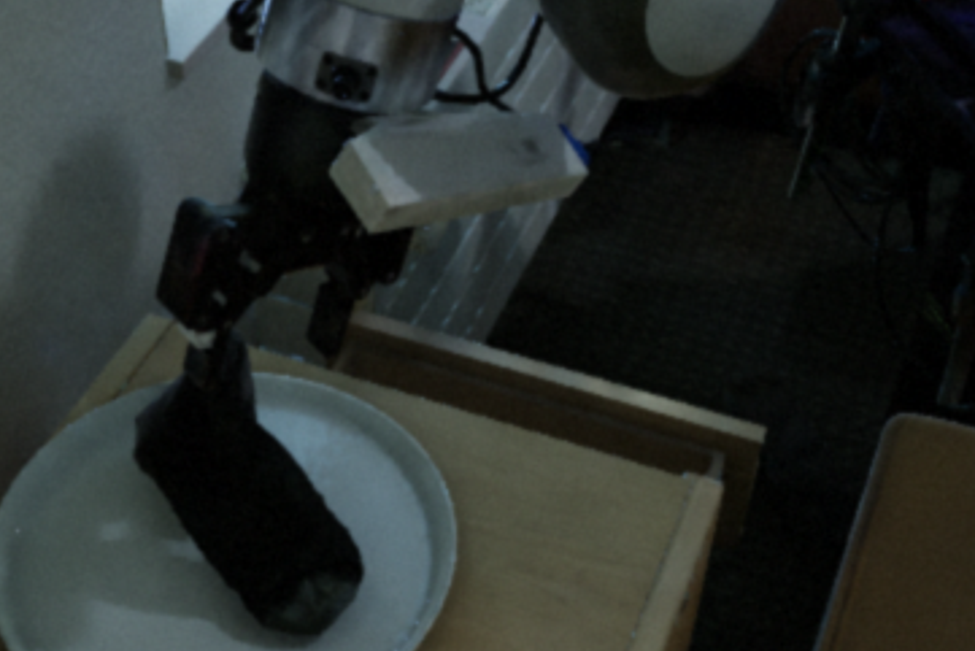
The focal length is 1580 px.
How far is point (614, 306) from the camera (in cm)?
212.5
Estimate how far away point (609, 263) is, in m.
2.186
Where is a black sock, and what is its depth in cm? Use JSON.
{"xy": [320, 576], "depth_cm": 85.1}
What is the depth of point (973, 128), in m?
1.205
